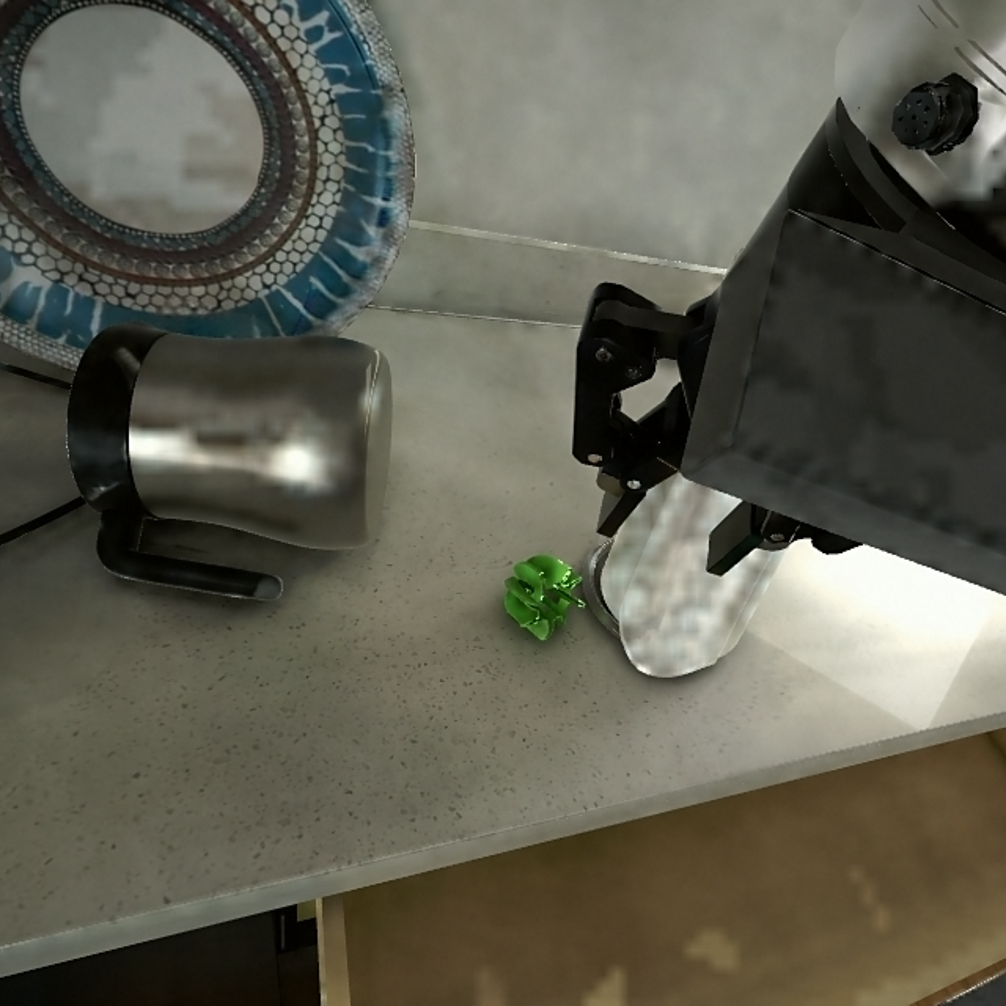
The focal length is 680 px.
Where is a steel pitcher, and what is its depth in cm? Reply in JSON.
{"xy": [264, 444], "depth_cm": 42.3}
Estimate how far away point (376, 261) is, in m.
0.657
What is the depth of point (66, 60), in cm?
53.4
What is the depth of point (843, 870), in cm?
63.7
